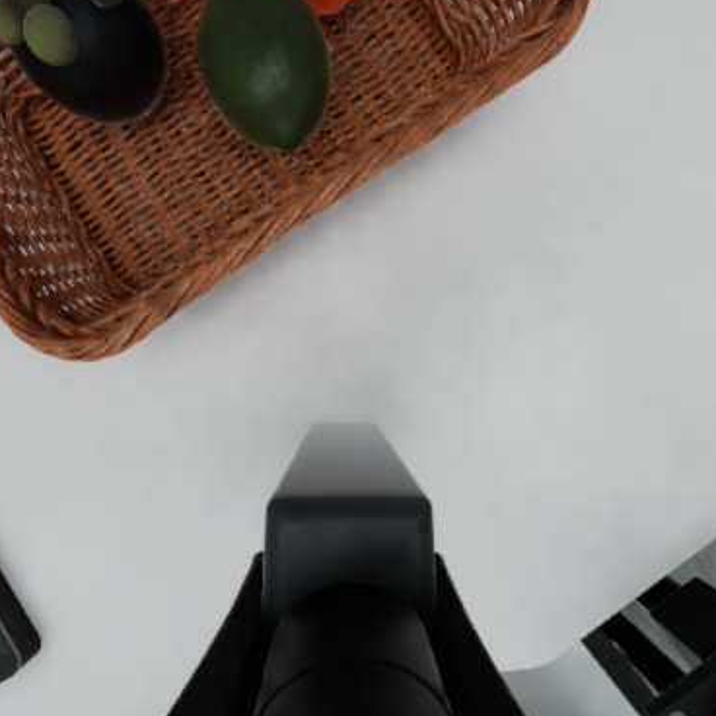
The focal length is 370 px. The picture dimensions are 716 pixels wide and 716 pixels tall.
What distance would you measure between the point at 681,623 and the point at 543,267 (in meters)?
0.231

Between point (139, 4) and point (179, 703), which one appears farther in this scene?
point (139, 4)

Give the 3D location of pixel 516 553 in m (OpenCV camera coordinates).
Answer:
(0.103, 0.128, 0.234)

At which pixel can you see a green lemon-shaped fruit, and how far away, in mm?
[244,49], 159 mm

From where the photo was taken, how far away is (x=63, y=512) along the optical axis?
0.758 feet

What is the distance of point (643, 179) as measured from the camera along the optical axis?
23.8cm

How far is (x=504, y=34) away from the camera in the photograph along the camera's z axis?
198 millimetres

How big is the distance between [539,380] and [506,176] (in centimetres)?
12.9

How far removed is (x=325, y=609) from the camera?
6.2cm

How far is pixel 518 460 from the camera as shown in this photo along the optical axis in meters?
0.235

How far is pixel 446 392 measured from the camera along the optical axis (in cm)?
23.5

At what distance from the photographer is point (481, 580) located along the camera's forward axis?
0.233m

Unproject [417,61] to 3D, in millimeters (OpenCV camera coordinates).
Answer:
(34, -168, 223)

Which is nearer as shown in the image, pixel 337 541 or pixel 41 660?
pixel 337 541

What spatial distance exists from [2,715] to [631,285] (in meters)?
0.493

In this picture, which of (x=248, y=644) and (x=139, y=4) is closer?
(x=248, y=644)

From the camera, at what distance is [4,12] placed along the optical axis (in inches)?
6.11

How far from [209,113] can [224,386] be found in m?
0.157
